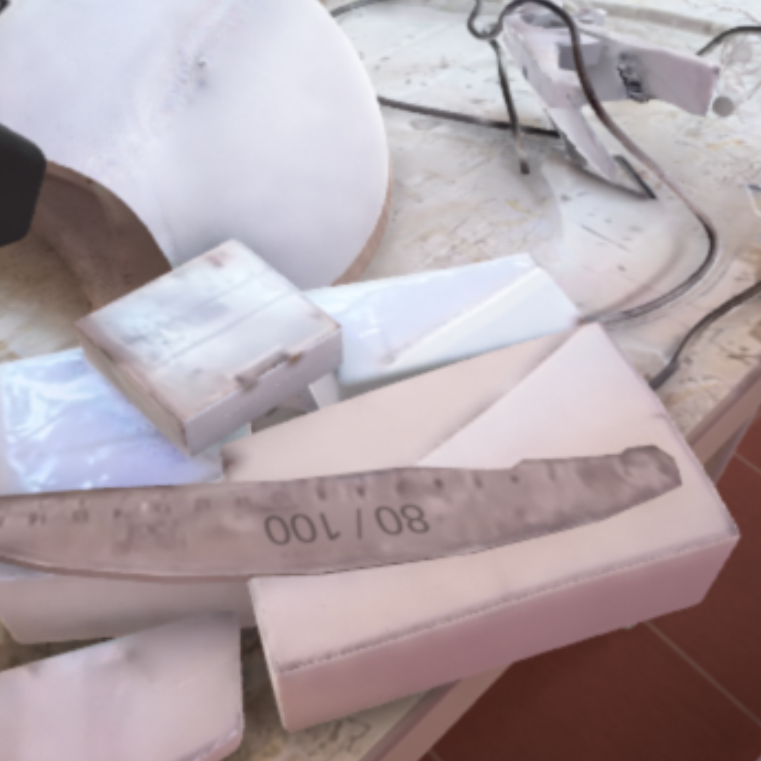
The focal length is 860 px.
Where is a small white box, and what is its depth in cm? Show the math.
Position in the image: (212, 314)
Endpoints: (123, 396), (297, 289)
Apparent size = √((297 - 123)² + (396 - 289)²) = 204 px
Physical size ≈ 5.5 cm
Distance from the camera = focal length · physical size / apparent size = 860 · 5.5 / 204 = 23.2 cm
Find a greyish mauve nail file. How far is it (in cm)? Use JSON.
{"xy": [241, 548], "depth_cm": 19.7}
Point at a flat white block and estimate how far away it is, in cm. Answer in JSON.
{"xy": [100, 755], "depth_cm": 19.0}
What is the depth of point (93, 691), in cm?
20.0
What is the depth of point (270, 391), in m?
0.226
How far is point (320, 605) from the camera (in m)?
0.190
